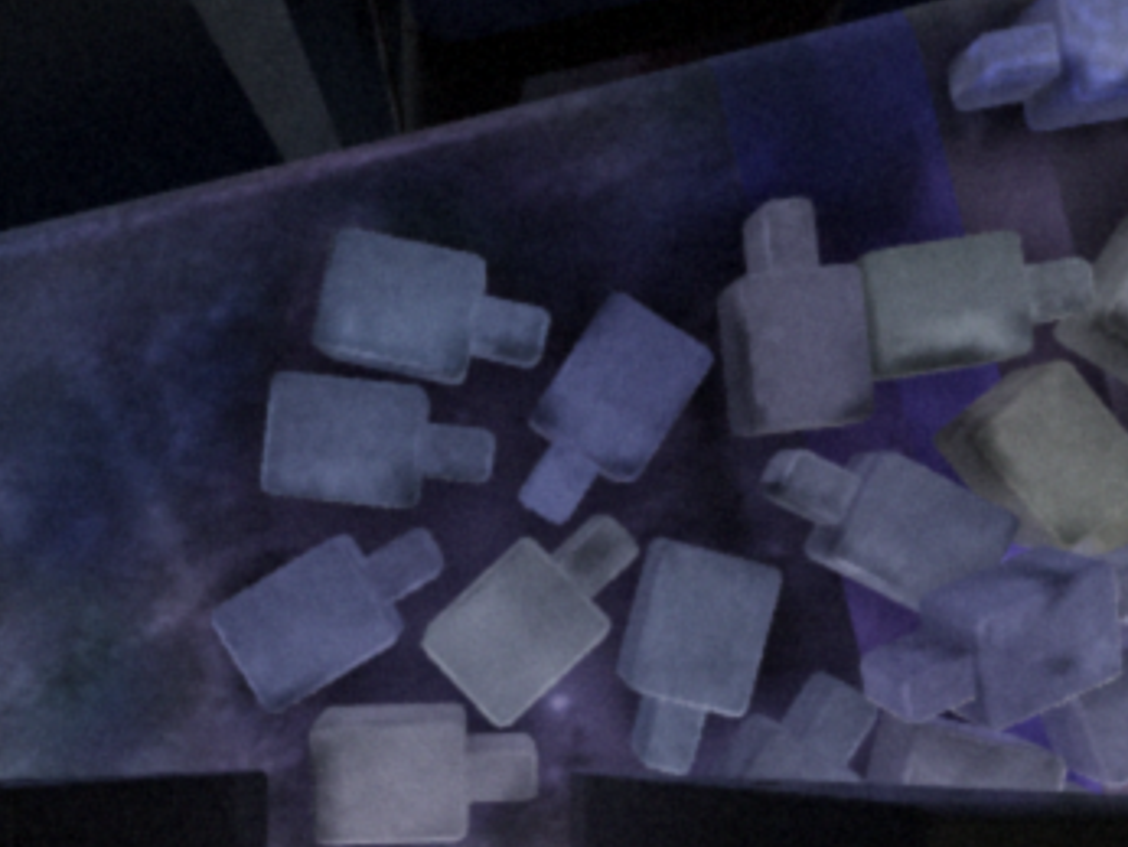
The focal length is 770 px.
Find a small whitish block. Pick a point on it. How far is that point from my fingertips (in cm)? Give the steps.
Where the fingertips would meet: pixel (418, 801), depth ~ 10.6 cm
Small whitish block: pixel (477, 630), depth ~ 10.6 cm
Ahead = object depth - fingertip depth = 10.6 - 10.6 = 0.0 cm
Right of the fingertips ~ 0.8 cm
Down from the fingertips ~ -2.3 cm
Total distance = sqrt(ahead**2 + right**2 + down**2) = sqrt(0.0**2 + 0.8**2 + (-2.3)**2) = 2.4 cm
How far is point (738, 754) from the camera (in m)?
0.11
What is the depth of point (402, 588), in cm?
10.8
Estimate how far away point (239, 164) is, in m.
0.23
